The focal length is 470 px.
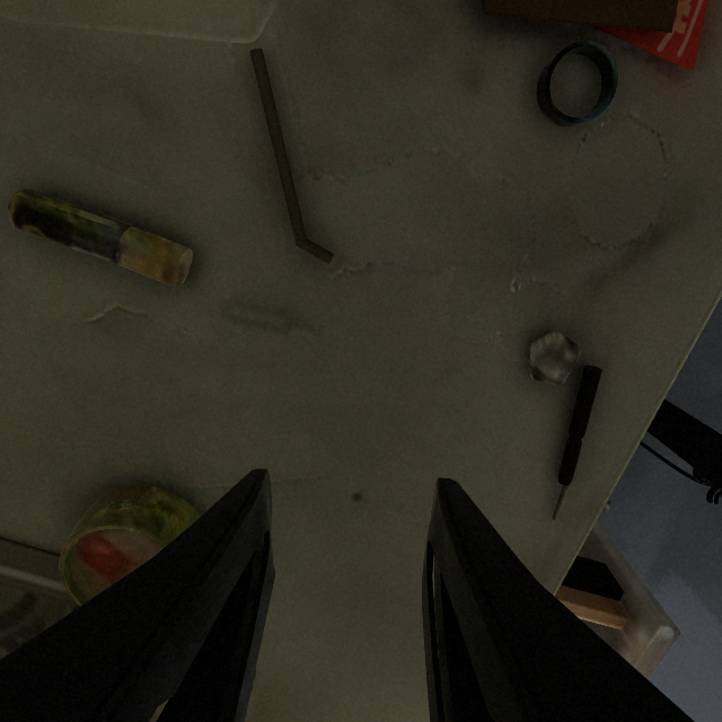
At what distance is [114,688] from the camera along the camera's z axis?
4.3 centimetres

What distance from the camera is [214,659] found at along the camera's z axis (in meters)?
0.08

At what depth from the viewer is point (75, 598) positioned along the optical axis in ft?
0.59

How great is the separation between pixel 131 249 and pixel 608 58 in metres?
0.15

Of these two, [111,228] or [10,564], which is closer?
[111,228]

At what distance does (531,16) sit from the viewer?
12.9 cm

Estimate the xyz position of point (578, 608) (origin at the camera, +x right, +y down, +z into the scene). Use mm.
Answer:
(180, 205, 390)

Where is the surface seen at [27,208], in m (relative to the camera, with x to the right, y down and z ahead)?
(-0.103, -0.047, 0.145)

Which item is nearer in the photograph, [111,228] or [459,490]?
[459,490]

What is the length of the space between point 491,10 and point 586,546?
48.2 centimetres

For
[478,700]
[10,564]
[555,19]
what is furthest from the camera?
[10,564]

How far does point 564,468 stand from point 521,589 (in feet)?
0.44

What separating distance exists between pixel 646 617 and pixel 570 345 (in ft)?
1.10

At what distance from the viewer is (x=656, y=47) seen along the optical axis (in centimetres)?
13.9

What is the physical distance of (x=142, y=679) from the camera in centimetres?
4.5

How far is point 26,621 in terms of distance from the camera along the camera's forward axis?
8.27 inches

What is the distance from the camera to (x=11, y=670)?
45mm
